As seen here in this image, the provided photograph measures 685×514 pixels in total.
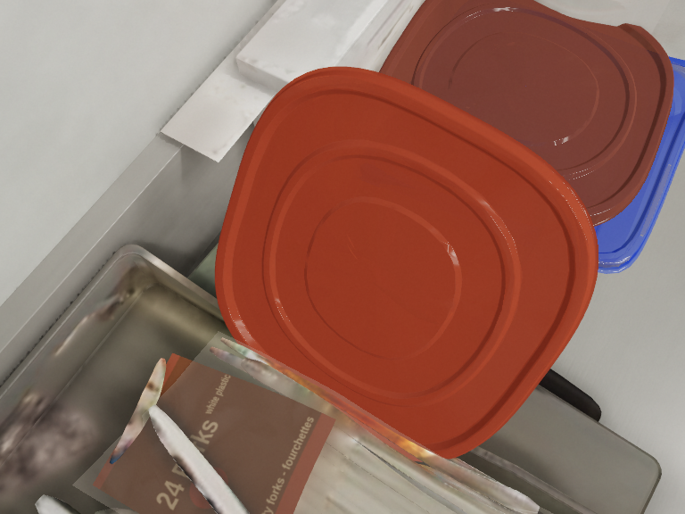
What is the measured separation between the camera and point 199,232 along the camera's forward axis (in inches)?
16.73

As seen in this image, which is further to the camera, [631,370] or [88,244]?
[631,370]

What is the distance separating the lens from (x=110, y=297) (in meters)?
0.36

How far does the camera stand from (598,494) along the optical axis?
325 millimetres

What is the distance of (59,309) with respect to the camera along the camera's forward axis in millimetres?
335

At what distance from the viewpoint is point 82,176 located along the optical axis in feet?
1.08

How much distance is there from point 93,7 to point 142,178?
0.312ft

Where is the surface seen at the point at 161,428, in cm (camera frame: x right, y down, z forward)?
(-7.8, 7.4, 28.2)

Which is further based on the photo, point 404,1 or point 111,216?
point 404,1

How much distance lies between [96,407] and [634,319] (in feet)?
1.08

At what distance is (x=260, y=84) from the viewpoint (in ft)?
1.22

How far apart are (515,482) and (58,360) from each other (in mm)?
240

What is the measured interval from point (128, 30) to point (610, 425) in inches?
13.46

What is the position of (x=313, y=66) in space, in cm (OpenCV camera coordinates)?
(-1.6, -10.5, 35.7)

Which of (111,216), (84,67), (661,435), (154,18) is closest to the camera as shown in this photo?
(84,67)

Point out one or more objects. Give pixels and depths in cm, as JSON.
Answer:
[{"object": "white plastic fork", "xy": [185, 446], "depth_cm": 27.9}]

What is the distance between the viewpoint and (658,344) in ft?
1.32

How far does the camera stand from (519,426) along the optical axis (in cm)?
34.3
